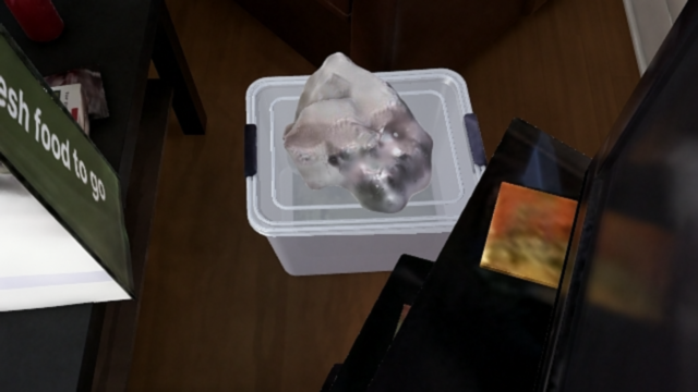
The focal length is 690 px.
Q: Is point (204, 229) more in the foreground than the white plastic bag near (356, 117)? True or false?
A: false
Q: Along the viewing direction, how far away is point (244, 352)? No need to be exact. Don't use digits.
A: one hundred thirty-eight centimetres
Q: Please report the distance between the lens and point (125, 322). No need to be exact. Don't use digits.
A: one hundred twenty-two centimetres
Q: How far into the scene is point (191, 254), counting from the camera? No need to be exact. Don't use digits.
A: one hundred forty-nine centimetres
